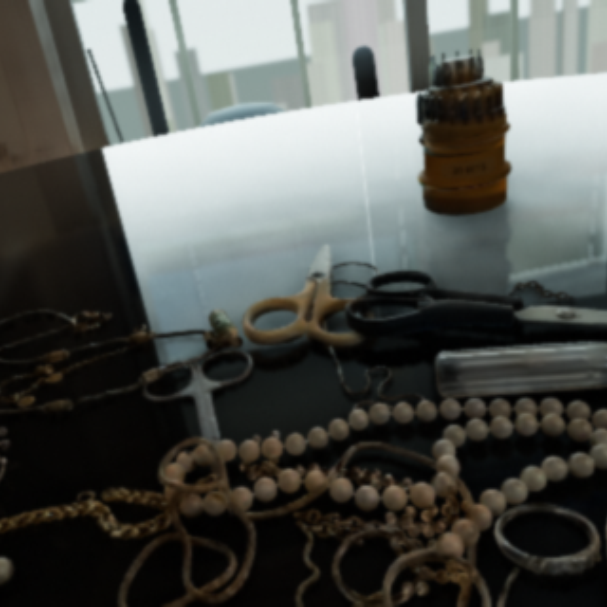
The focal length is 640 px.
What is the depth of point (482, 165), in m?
0.363
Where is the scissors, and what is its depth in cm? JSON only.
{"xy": [441, 312], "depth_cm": 24.8}
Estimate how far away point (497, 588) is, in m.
0.147
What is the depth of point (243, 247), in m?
0.389
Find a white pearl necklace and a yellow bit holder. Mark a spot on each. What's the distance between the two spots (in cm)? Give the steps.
White pearl necklace: pixel (471, 526), depth ≈ 15.5 cm
Yellow bit holder: pixel (465, 128), depth ≈ 35.2 cm
Offset across the image ≈ 16.0 cm
Depth offset = 35.2 − 15.5 = 19.7 cm
Distance = √(offset across the image² + depth offset²) = √(16.0² + 19.7²) = 25.4 cm
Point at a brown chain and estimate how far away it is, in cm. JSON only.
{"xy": [200, 594], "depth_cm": 15.5}
